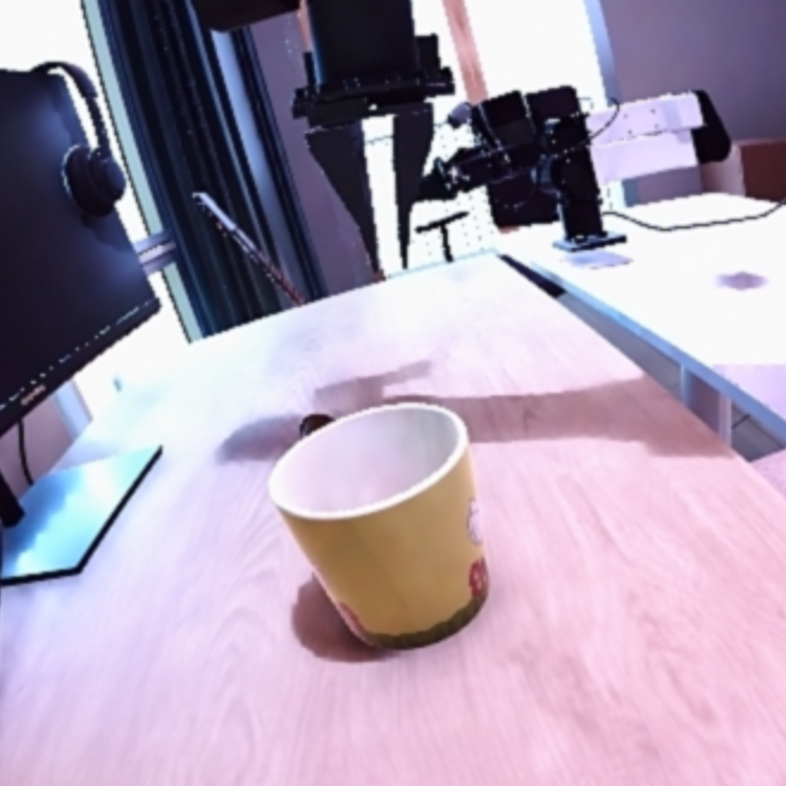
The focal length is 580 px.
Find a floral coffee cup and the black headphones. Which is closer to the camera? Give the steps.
Floral coffee cup: pixel (410, 589), depth ≈ 21.4 cm
Black headphones: pixel (105, 184), depth ≈ 47.2 cm
Compare the depths: 21.4 < 47.2
Closer to the camera: floral coffee cup
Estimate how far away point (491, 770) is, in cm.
17.7
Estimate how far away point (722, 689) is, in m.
0.179
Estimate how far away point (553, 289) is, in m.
1.590
